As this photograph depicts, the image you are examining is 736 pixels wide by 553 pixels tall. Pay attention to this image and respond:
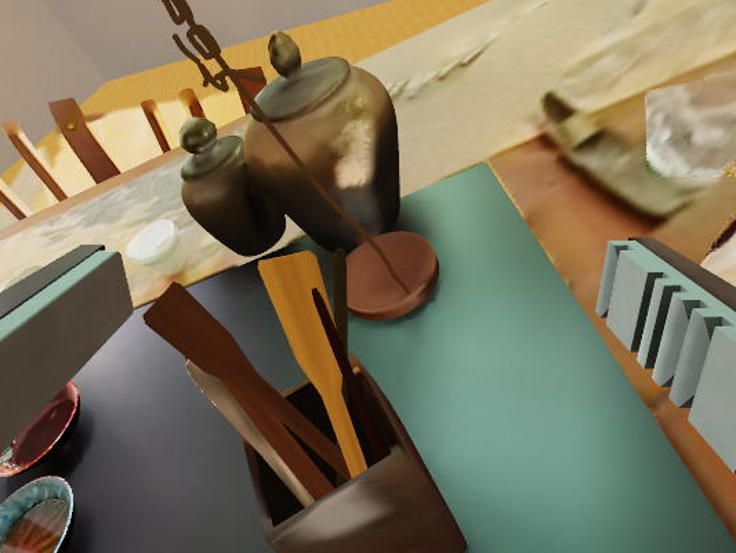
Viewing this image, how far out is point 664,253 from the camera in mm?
70

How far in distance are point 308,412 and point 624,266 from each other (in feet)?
0.645

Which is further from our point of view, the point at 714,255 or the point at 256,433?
the point at 714,255

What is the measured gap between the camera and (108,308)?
0.242ft

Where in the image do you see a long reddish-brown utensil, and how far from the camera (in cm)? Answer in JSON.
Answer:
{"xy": [283, 448], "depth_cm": 23.1}

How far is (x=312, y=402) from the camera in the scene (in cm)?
24.0

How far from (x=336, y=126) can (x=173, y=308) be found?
8.09 inches

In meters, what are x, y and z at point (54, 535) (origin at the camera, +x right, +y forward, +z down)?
(-0.215, 0.347, 0.178)

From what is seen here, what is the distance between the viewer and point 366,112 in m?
0.367

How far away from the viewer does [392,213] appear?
439 mm

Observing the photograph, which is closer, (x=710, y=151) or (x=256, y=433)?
(x=256, y=433)

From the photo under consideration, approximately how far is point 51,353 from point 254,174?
35.3 cm

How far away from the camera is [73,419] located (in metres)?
0.407

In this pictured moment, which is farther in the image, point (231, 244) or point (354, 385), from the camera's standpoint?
point (231, 244)

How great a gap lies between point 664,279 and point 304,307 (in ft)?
0.546

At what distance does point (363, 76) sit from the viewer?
1.262ft

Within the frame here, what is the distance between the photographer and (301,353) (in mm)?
225

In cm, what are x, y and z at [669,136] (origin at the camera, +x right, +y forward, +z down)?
(23.0, 38.2, -10.7)

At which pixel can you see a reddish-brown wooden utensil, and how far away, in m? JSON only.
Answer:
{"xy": [217, 355], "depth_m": 0.210}
